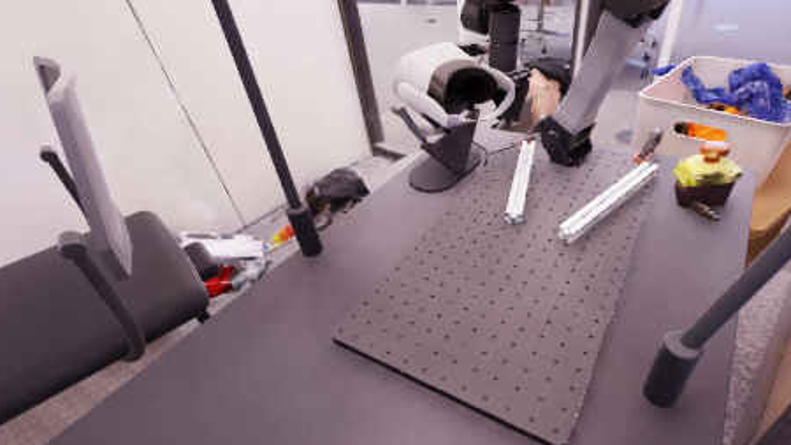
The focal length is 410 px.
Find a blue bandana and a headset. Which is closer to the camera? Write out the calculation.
Blue bandana: at (754, 87), depth ~ 97.8 cm
Headset: at (419, 78), depth ~ 65.6 cm
Compare the depths: 65.6 < 97.8
Answer: headset
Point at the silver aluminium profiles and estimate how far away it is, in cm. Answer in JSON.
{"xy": [584, 224], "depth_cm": 59.8}
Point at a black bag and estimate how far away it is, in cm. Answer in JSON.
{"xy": [331, 199], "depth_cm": 207.2}
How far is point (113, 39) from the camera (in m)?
1.501
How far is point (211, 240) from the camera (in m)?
1.847
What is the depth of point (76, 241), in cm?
59.2
